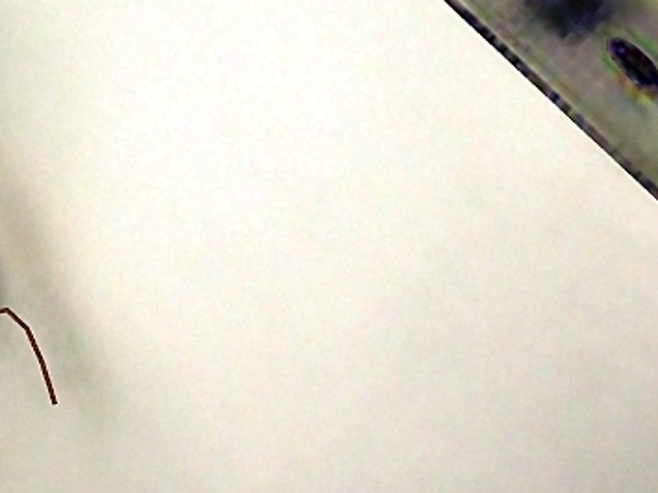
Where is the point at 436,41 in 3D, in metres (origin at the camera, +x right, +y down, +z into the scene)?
(0.015, -0.029, 0.207)

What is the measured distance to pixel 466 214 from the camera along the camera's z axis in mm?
206

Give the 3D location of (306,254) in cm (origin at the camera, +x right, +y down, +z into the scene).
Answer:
(-0.3, 0.1, 20.3)

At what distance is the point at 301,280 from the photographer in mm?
203

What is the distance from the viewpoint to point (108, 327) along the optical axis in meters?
0.199

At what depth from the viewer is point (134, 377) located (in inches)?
7.83

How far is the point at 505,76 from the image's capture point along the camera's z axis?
0.208m

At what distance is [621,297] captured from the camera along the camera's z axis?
208 millimetres

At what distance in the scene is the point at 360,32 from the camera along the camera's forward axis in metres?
0.206

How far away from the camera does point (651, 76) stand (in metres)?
0.210

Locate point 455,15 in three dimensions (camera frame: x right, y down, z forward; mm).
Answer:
(18, -33, 208)

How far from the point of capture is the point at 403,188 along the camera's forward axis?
0.673 feet
